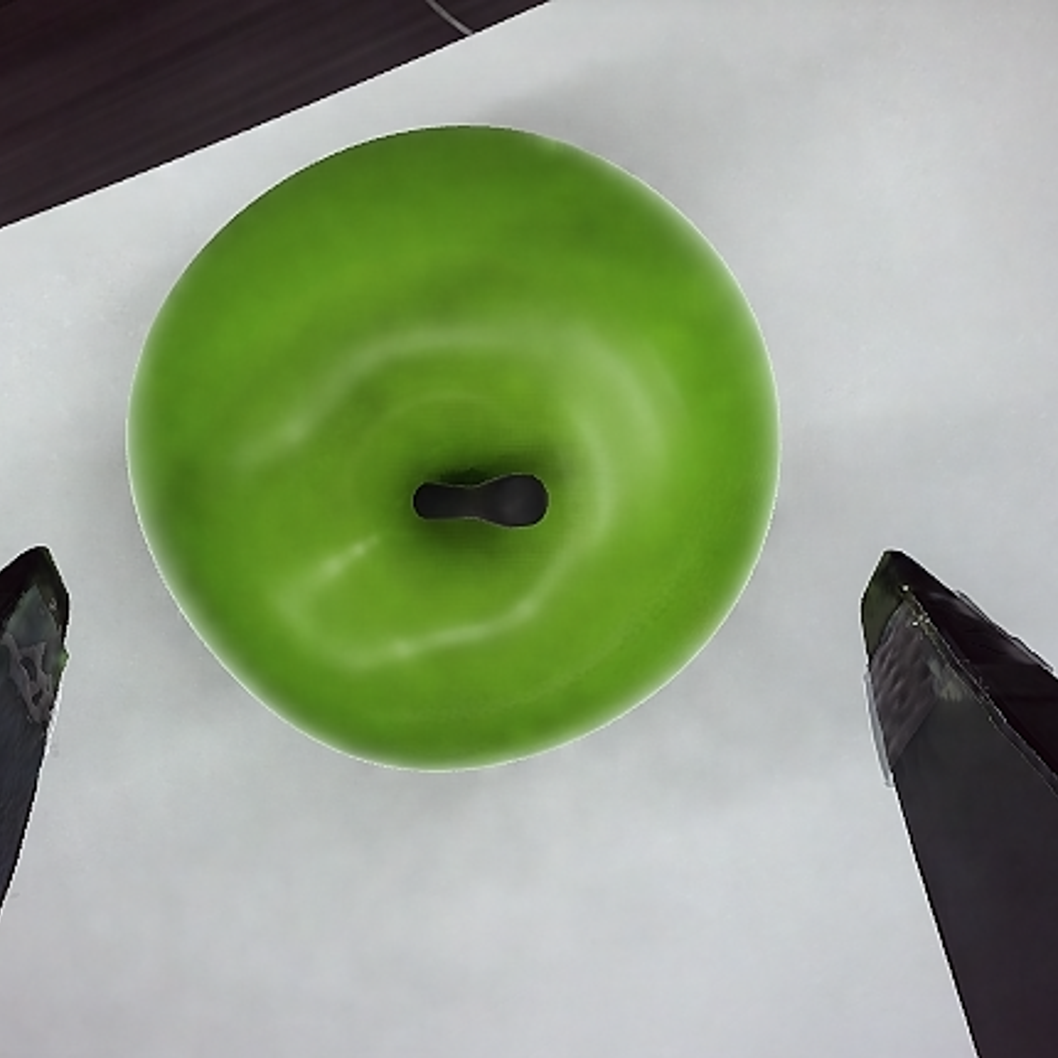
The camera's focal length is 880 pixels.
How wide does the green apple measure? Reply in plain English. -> I'd say 6.9 centimetres.
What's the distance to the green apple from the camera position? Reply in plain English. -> The camera is 8.6 centimetres from the green apple.
